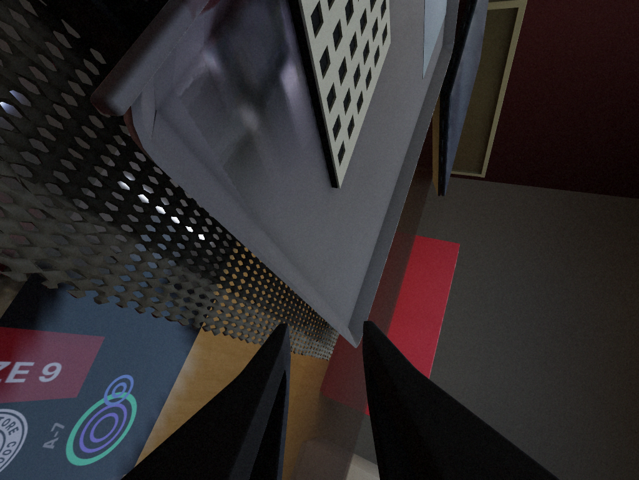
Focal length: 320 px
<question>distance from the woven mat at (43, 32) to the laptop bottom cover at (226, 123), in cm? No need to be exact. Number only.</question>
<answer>4</answer>
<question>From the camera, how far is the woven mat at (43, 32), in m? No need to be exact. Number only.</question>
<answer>0.06</answer>
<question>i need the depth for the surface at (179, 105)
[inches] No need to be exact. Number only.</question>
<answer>3</answer>
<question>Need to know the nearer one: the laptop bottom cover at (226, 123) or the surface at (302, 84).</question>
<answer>laptop bottom cover at (226, 123)</answer>
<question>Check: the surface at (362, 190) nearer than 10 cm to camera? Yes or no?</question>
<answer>No.</answer>
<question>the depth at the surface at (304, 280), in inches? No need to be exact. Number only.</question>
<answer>6</answer>
